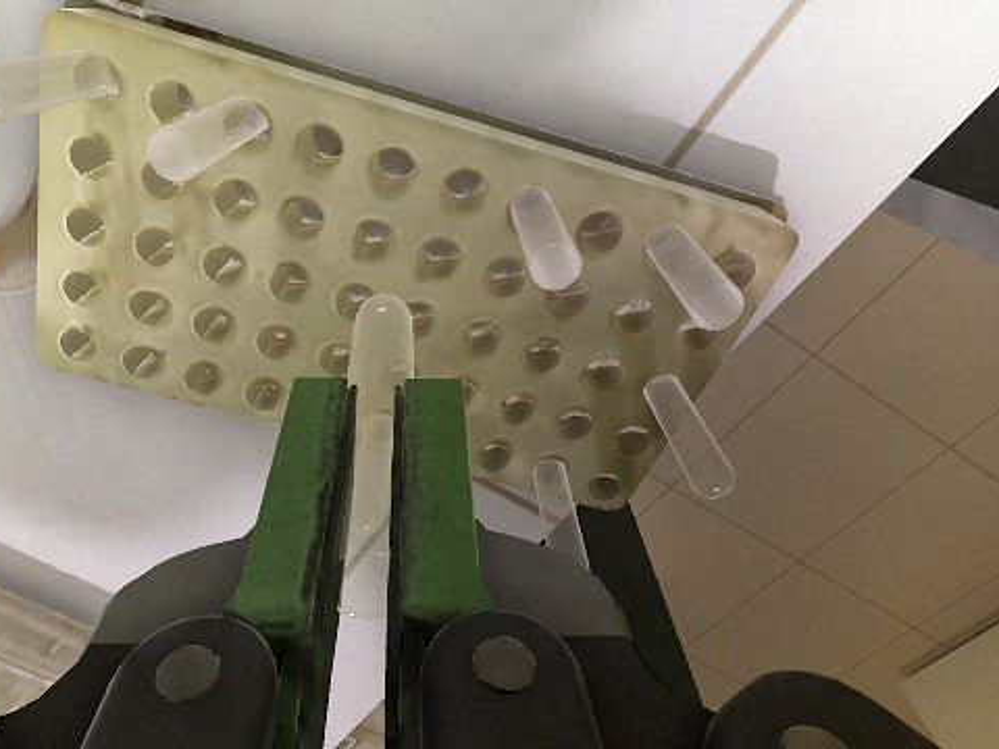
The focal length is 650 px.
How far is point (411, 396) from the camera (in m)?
0.081
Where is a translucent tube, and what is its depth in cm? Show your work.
Position in the image: (236, 123)
Opposite edges: (194, 112), (217, 160)
Size in the image = sqrt((217 - 194)**2 + (160 - 112)**2) = 53 px
Physical size ~ 1.2 cm
Depth = focal length * physical size / size in the image = 650 * 1.2 / 53 = 14.7 cm
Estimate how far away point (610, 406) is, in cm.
21.8
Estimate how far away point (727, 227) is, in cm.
18.6
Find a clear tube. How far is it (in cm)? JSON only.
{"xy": [544, 238], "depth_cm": 14.3}
